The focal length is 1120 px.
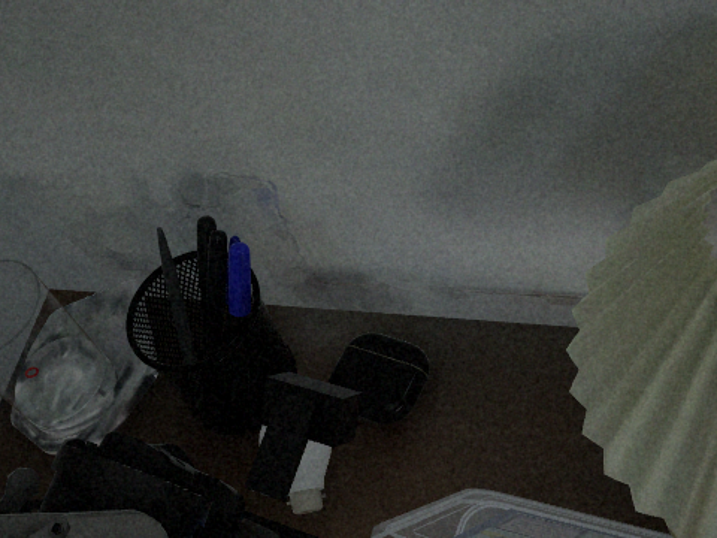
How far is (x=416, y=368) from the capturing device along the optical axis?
0.71m

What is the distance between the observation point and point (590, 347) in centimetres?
53.3

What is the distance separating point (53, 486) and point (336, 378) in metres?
0.33

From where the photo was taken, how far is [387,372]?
71.2 centimetres

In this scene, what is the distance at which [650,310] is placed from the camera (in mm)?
471

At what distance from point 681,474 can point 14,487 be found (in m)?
0.28

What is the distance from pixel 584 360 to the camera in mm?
541

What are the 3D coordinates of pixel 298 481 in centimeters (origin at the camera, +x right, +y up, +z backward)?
(-3.7, -12.9, -67.9)

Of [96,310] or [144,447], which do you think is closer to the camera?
[144,447]

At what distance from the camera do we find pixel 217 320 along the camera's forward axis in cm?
70.7

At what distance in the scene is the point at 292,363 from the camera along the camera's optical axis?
0.75m

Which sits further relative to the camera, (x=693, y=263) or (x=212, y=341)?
(x=212, y=341)

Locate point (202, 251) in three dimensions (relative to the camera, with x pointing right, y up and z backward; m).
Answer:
(-0.097, 0.011, -0.694)

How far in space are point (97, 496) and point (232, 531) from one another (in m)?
0.09

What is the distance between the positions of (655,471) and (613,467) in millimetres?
28

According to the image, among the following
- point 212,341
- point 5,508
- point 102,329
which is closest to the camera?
point 5,508

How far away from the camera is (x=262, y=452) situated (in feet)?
1.74
